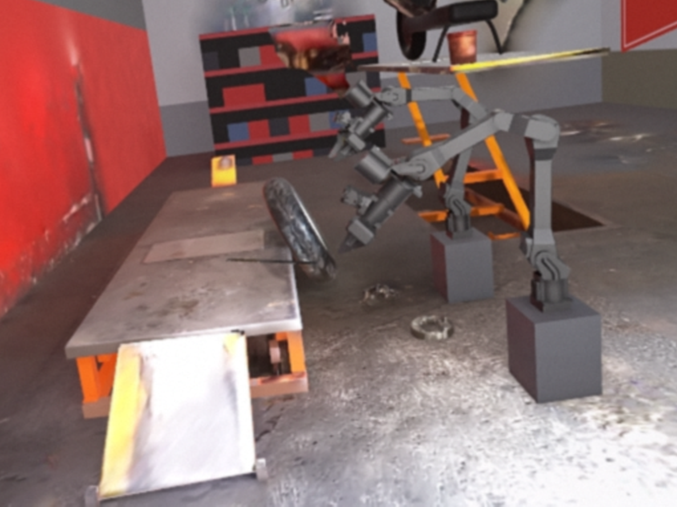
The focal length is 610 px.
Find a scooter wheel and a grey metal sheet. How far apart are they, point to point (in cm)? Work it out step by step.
Scooter wheel: at (299, 220), depth ≈ 192.4 cm
Grey metal sheet: at (240, 246), depth ≈ 202.5 cm
Difference across the image ≈ 20.9 cm
Depth difference = 202.5 - 192.4 = 10.1 cm
Straight-line distance = sqrt(difference across the image^2 + depth difference^2) = sqrt(20.9^2 + 10.1^2) = 23.2 cm
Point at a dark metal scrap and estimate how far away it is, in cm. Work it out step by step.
Pixel: (384, 292)
Edges: (365, 294), (399, 294)
Apparent span = 399 - 365 = 34 px
True span ≈ 10.9 cm
Depth = focal length * true span / apparent span = 610 * 10.9 / 34 = 195.6 cm
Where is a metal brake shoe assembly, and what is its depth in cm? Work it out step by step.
Pixel: (413, 328)
Edges: (410, 328), (453, 328)
Apparent span = 453 - 410 = 43 px
True span ≈ 11.2 cm
Depth = focal length * true span / apparent span = 610 * 11.2 / 43 = 158.9 cm
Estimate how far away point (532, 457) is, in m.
1.135
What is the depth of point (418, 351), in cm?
158.0
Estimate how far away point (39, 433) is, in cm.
141.3
